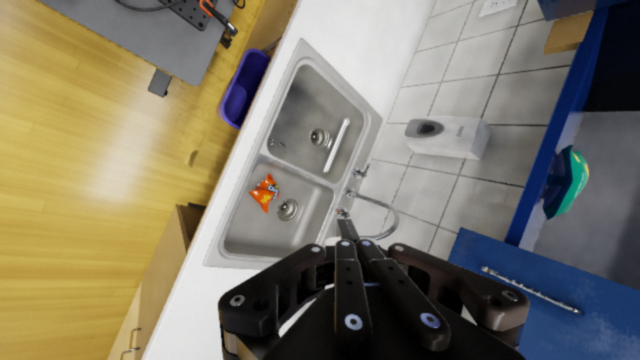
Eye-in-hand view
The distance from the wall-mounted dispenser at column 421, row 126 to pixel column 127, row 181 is 1.538 meters.
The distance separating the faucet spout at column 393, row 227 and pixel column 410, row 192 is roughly 0.230 meters.
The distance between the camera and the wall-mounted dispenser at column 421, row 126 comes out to 0.805 meters.
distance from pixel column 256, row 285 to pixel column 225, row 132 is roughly 1.513 meters
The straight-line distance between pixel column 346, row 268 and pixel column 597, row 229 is 0.767 meters.
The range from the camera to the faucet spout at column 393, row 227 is 0.708 meters.
